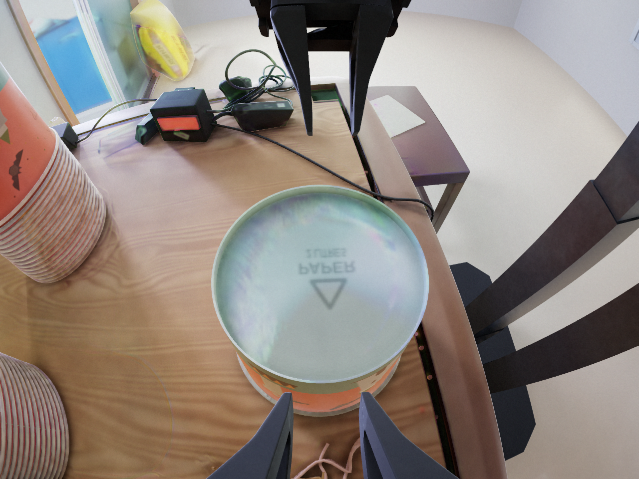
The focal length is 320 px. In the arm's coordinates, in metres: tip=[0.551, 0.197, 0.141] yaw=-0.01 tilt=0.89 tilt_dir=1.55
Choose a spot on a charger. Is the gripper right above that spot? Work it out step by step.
Charger: at (172, 109)
Going straight down, the gripper lands at: (321, 409)
Error right in the image ≈ -0.209 m
Error up in the image ≈ 0.356 m
Image right, in the arm's axes = (cos(yaw), sin(yaw)) = (cos(-0.01), sin(-0.01)) = (1.000, -0.010)
Image up, in the arm's axes = (-sin(yaw), cos(yaw)) = (0.010, 1.000)
Move = error right · image right + error up · image up = -0.209 · (1.000, -0.010) + 0.356 · (0.010, 1.000) = (-0.205, 0.358) m
New position = tip + move = (0.551, 0.197) + (-0.205, 0.358) = (0.346, 0.555) m
Length of the move = √((-0.205)² + 0.358²) = 0.413 m
Lined up (within 0.02 m)? 0.413 ≥ 0.02, so no
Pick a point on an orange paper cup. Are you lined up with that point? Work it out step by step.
Orange paper cup: at (309, 302)
Going straight down, the gripper lands at: (321, 409)
Error right in the image ≈ -0.009 m
Error up in the image ≈ 0.058 m
Image right, in the arm's axes = (cos(yaw), sin(yaw)) = (cos(-0.01), sin(-0.01)) = (1.000, -0.010)
Image up, in the arm's axes = (-sin(yaw), cos(yaw)) = (0.010, 1.000)
Move = error right · image right + error up · image up = -0.009 · (1.000, -0.010) + 0.058 · (0.010, 1.000) = (-0.008, 0.058) m
New position = tip + move = (0.551, 0.197) + (-0.008, 0.058) = (0.543, 0.255) m
Length of the move = √((-0.008)² + 0.058²) = 0.059 m
Lined up (within 0.02 m)? 0.059 ≥ 0.02, so no
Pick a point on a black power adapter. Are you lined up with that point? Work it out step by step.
Black power adapter: at (254, 119)
Going straight down, the gripper lands at: (321, 409)
Error right in the image ≈ -0.096 m
Error up in the image ≈ 0.372 m
Image right, in the arm's axes = (cos(yaw), sin(yaw)) = (cos(-0.01), sin(-0.01)) = (1.000, -0.010)
Image up, in the arm's axes = (-sin(yaw), cos(yaw)) = (0.010, 1.000)
Move = error right · image right + error up · image up = -0.096 · (1.000, -0.010) + 0.372 · (0.010, 1.000) = (-0.092, 0.373) m
New position = tip + move = (0.551, 0.197) + (-0.092, 0.373) = (0.459, 0.570) m
Length of the move = √((-0.092)² + 0.373²) = 0.384 m
Lined up (within 0.02 m)? 0.384 ≥ 0.02, so no
